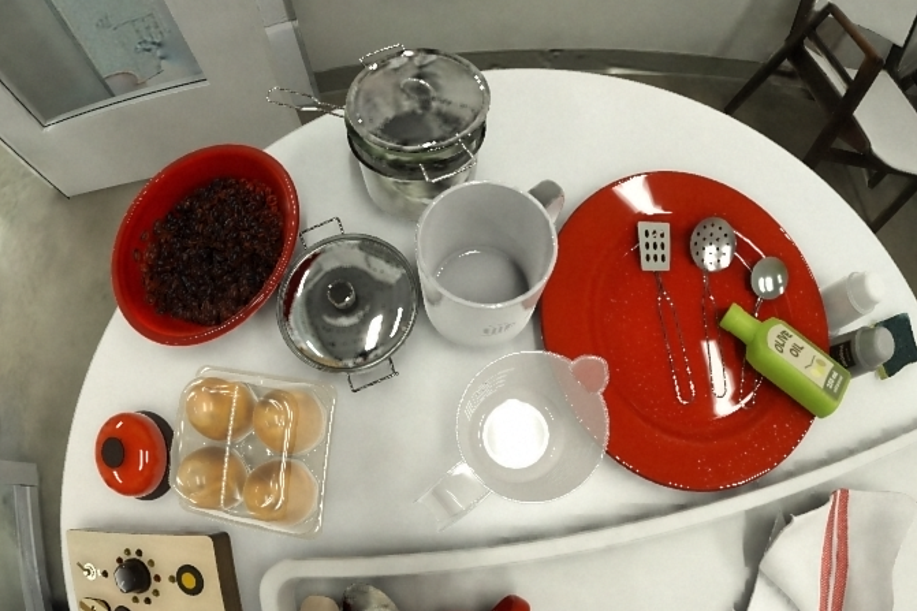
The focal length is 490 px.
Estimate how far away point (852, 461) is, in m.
0.300
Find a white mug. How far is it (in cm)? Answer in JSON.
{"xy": [503, 261], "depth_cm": 36.3}
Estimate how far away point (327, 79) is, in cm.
125.0
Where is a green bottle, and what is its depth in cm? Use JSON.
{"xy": [823, 397], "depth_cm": 29.5}
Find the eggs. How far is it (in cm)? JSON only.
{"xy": [280, 443], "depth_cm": 25.5}
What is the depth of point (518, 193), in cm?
28.2
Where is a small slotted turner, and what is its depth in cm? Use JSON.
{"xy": [649, 252], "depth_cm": 36.6}
